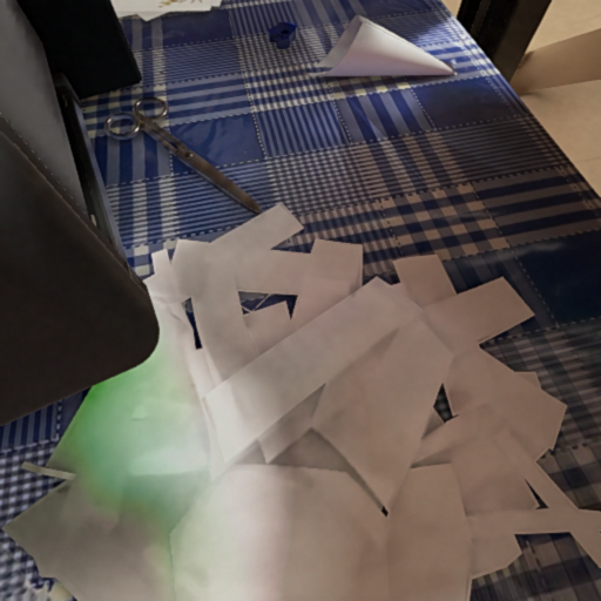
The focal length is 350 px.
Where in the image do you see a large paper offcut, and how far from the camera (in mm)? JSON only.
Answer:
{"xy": [271, 375], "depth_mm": 189}

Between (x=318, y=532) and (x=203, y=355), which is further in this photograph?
(x=203, y=355)

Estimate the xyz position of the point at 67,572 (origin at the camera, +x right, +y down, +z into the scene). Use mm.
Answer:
(-108, 126, 161)

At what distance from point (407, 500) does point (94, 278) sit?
6.63 inches

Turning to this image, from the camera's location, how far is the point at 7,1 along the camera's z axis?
21.2 centimetres

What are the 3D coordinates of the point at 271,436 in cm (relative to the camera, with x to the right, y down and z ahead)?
(-1.4, 6.8, 17.3)

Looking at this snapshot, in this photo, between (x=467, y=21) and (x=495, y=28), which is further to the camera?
(x=467, y=21)

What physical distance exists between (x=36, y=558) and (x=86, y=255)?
15.2 cm

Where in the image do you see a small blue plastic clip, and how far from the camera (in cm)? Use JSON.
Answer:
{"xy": [279, 33], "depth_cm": 35.6}

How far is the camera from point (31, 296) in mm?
110

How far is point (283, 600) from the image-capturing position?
152 millimetres

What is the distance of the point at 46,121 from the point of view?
18.2 cm

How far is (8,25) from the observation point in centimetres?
19.2

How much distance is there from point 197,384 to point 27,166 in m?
0.129

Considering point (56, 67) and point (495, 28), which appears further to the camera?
point (495, 28)

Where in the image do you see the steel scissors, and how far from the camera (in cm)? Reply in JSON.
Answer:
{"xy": [188, 159], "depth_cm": 28.1}

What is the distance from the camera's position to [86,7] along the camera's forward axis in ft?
0.839

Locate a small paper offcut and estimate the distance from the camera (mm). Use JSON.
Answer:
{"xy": [416, 569], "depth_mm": 157}

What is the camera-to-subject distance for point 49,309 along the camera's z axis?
4.64 inches

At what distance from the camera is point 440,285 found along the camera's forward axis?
0.222 m
